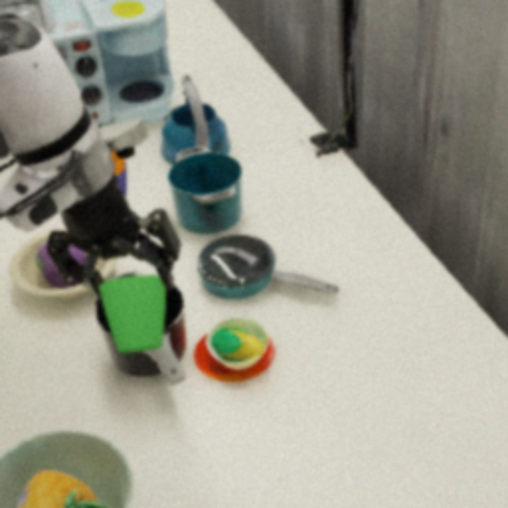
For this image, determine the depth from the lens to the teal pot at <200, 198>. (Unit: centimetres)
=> 133 cm.
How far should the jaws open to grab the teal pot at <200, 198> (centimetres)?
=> 11 cm or so.
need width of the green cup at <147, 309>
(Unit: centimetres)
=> 7 cm wide.
